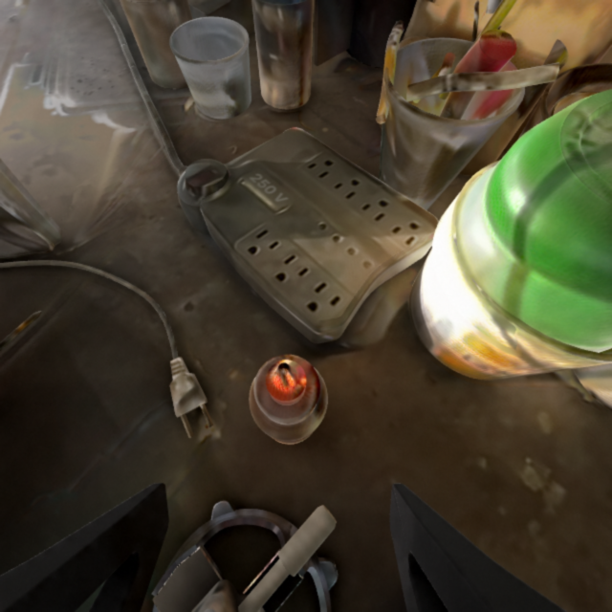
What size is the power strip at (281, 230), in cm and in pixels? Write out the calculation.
Physical size ≈ 12.3 cm
Edge pixels: (238, 273), (353, 162)
Apparent size = √((353 - 238)² + (273 - 162)²) = 160 px
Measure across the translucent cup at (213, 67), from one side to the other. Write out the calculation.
Physical size ≈ 5.8 cm
Edge pixels: (181, 69), (249, 66)
Apparent size = √((249 - 181)² + (69 - 66)²) = 68 px
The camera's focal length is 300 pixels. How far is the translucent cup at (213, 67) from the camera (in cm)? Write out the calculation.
Depth = focal length · physical size / apparent size = 300 · 5.8 / 68 = 25.6 cm
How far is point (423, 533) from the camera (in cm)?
6.1
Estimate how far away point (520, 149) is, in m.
0.113
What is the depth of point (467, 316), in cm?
13.8
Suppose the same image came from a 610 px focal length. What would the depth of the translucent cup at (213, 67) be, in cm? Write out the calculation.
Depth = focal length · physical size / apparent size = 610 · 5.8 / 68 = 52.0 cm
